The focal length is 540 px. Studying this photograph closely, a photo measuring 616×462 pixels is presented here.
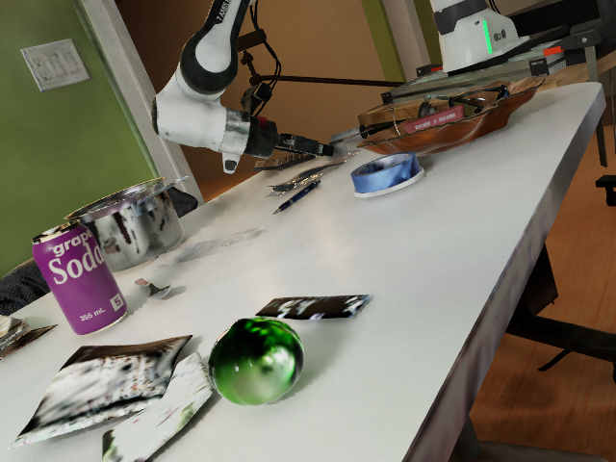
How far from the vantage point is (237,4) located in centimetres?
96.7

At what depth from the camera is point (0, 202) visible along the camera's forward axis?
4.617 ft

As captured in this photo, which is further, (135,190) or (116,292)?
(135,190)

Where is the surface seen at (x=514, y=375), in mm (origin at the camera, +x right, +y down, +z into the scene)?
(542, 380, 1425)

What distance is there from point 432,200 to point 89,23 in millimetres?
1394

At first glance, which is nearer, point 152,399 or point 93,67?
point 152,399

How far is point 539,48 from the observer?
50.32 inches

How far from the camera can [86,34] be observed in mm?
1660

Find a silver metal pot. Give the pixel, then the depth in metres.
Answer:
(139,238), 0.837 metres

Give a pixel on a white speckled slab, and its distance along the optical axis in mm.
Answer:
[137,448], 344 mm

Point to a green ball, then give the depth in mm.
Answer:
[257,360], 331 mm

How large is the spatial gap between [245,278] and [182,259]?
0.211 m

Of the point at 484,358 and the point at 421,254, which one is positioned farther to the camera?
the point at 421,254

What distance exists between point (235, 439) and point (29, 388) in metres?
0.304

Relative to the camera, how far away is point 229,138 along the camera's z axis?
3.337 feet

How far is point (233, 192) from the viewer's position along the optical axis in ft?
3.888

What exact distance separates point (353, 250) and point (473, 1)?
913mm

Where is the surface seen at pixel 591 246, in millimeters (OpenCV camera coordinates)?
(1006, 56, 1926)

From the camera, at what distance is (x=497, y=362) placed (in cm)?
150.2

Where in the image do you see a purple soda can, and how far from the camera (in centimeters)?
[78,299], 59.4 centimeters

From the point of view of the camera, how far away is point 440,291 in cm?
41.6
